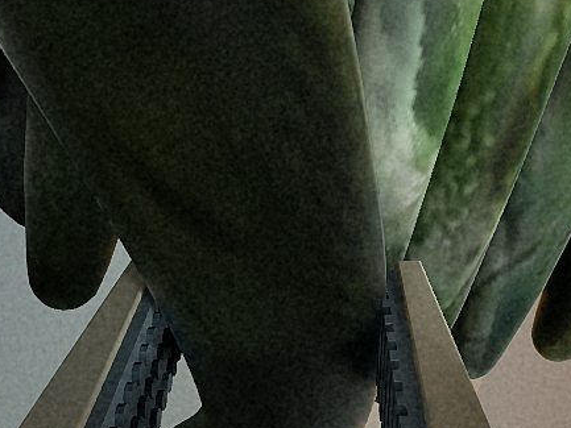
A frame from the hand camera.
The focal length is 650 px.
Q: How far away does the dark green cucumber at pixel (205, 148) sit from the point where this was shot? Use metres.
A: I'd estimate 0.062 m.
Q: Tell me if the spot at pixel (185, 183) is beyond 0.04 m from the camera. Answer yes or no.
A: Yes.
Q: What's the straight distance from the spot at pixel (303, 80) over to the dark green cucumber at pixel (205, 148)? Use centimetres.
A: Best guess: 1.1 cm.
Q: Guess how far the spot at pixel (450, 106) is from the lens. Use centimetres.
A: I'd estimate 18.2 cm.
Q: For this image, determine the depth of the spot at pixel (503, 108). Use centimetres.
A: The spot at pixel (503, 108) sits about 18.5 cm away.
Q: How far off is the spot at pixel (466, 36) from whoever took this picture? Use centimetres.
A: Maybe 16.9 cm.
